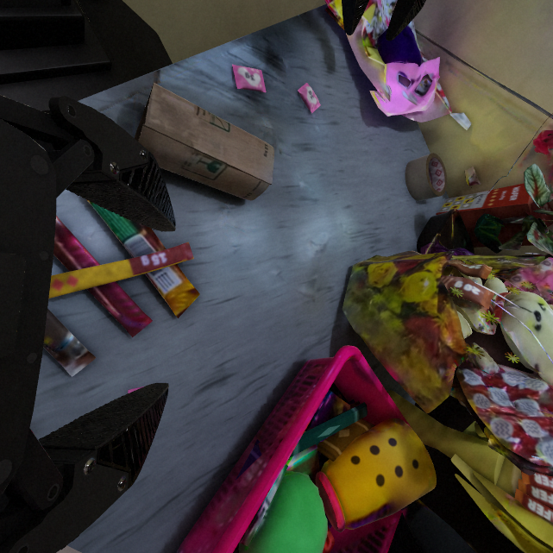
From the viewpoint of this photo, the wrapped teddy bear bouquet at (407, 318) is thirty-seven centimetres away.
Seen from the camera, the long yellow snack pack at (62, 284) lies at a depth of twenty-four centimetres.
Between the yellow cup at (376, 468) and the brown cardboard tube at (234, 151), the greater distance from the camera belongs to the yellow cup.
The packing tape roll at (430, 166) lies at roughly sixty-one centimetres from the camera.
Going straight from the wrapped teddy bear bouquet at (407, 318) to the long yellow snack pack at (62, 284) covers thirty-eight centimetres.
